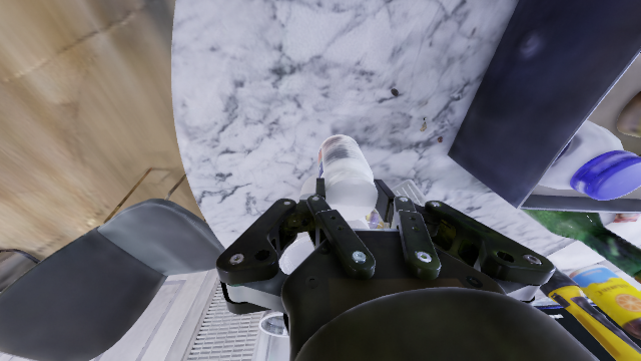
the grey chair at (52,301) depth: 25 in.
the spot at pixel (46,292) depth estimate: 25 in.
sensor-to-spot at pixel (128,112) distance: 37 in.
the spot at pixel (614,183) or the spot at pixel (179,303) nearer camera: The spot at pixel (614,183).
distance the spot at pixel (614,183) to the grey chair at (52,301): 52 in.
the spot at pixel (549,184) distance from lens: 7 in.
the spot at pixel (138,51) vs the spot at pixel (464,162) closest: The spot at pixel (464,162).
